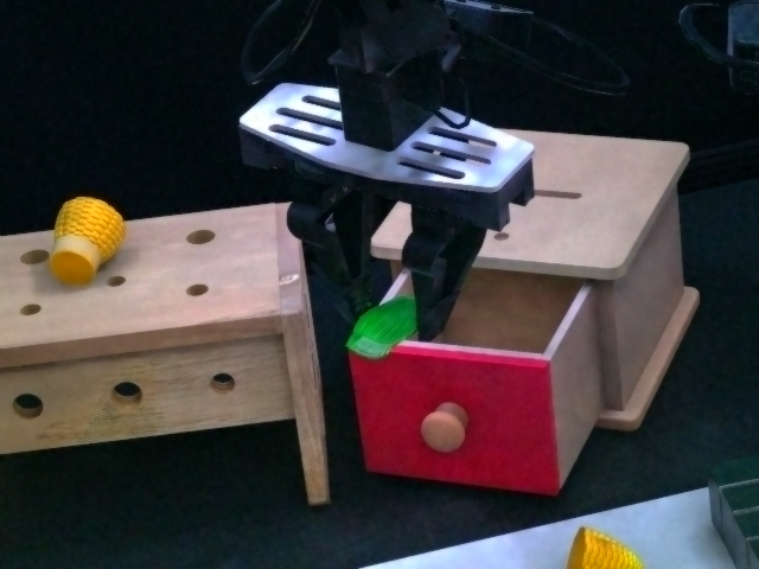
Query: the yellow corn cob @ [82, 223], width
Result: 0.1 feet, roughly.
